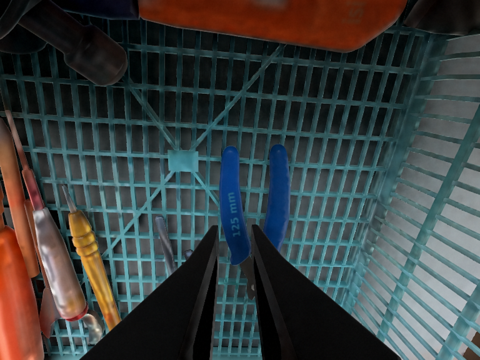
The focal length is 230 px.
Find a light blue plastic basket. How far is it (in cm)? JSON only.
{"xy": [362, 240], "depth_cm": 15.8}
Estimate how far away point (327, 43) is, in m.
0.108
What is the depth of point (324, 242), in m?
0.157
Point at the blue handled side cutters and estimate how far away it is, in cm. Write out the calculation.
Pixel: (232, 227)
Opposite edges: (221, 225), (245, 222)
Size in the image = √((245 - 221)² + (225 - 222)²) = 24 px
Real size ≈ 1.5 cm
Distance = focal length · real size / size in the image = 230 · 1.5 / 24 = 14.4 cm
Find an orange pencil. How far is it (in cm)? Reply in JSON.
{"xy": [25, 242], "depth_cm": 14.0}
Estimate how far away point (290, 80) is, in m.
0.123
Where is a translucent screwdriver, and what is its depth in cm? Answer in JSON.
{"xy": [63, 292], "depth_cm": 14.6}
